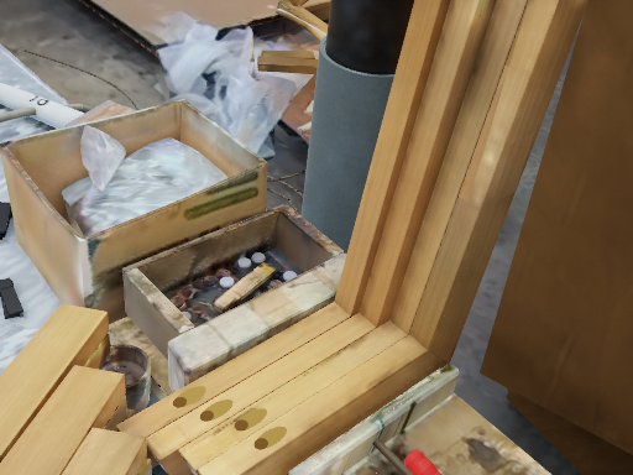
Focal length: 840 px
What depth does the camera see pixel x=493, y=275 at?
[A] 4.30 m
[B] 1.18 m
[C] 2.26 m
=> C
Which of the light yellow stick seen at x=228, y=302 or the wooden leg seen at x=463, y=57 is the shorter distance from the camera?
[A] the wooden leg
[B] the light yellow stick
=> A
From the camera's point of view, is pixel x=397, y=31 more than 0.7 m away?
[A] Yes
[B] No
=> A
